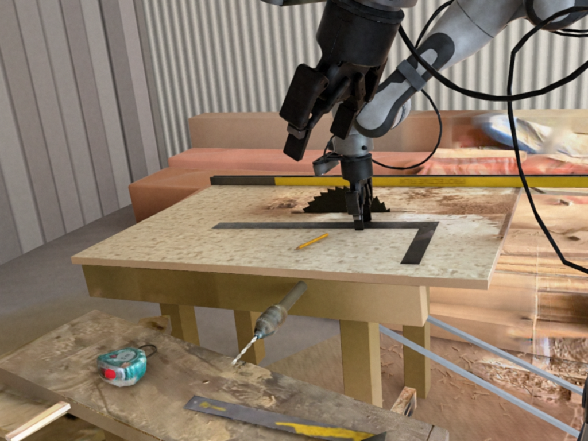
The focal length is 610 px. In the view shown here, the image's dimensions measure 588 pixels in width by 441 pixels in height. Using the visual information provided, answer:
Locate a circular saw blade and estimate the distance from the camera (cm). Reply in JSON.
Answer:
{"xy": [339, 202], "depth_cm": 161.0}

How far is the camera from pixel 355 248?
1.34m

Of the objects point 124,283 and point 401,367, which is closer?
point 124,283

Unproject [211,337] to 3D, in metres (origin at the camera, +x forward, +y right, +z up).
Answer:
(2.416, -0.326, -0.465)

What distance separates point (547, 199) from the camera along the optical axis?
2.69m

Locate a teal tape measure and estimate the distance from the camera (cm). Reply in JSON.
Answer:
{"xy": [114, 364], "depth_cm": 106.3}

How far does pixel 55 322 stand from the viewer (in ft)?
8.66

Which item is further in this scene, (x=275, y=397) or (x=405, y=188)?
(x=405, y=188)

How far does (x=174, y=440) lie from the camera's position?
0.95 m

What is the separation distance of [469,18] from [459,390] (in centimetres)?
125.1

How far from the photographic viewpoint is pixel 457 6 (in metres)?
1.20

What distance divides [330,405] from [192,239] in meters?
0.66

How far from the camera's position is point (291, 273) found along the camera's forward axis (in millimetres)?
1277

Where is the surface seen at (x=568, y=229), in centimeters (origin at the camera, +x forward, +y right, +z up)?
(234.8, 105.7, -3.6)

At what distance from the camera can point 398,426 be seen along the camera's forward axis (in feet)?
3.28

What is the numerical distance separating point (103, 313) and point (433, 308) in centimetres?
138.3

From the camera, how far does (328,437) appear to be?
3.134 ft

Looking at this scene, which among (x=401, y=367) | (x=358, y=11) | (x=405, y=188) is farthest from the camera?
(x=401, y=367)

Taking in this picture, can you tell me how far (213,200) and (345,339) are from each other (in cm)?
73.1
